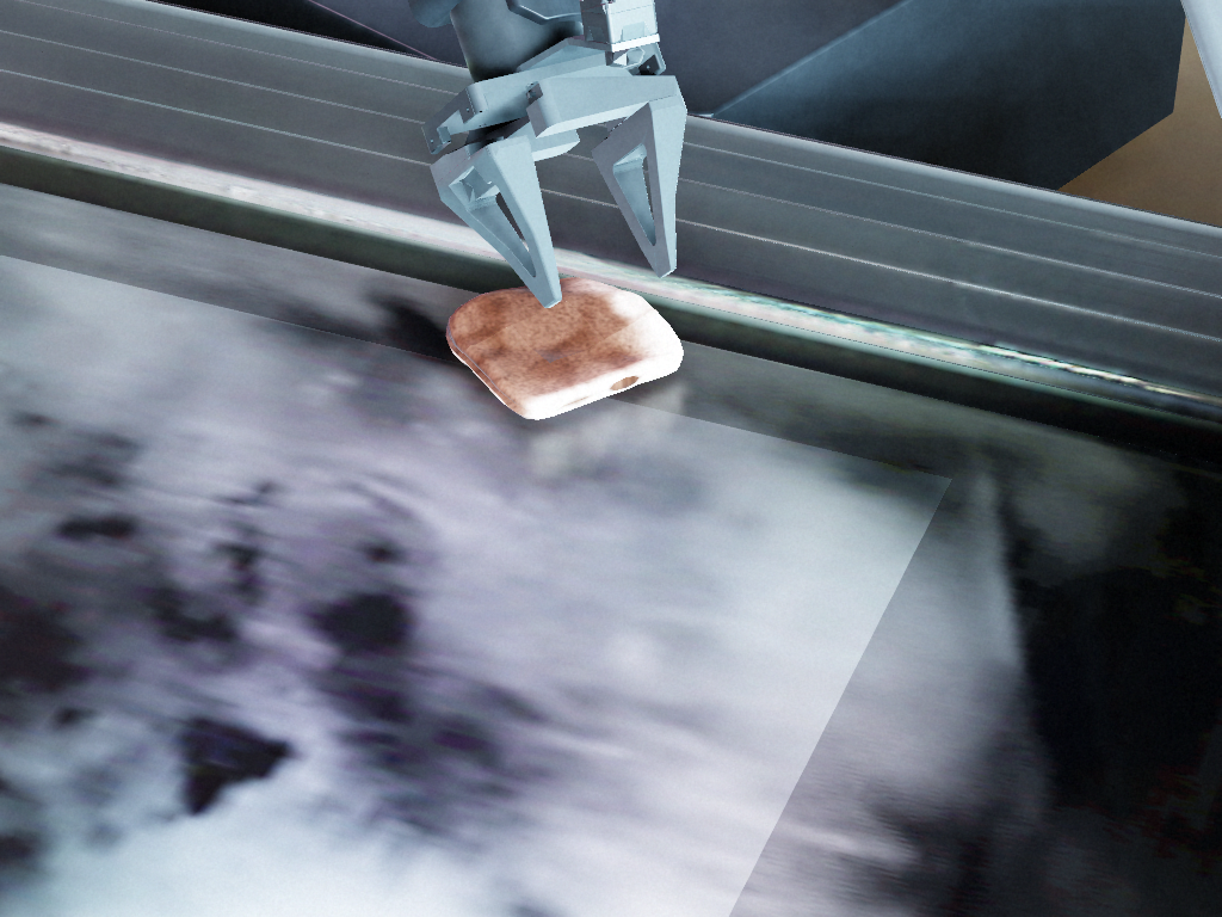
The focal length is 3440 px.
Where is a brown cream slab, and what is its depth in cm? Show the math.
Location: (566, 359)
Opposite edges: (473, 371), (651, 306)
Span in pixels = sqrt((651 - 473)**2 + (371 - 306)**2) = 189 px
Real span ~ 8.9 cm
Distance from the camera = focal length * real span / span in pixels = 3440 * 8.9 / 189 = 162.0 cm
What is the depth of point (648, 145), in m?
1.593
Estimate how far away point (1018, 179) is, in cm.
214.2
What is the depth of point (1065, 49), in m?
2.119
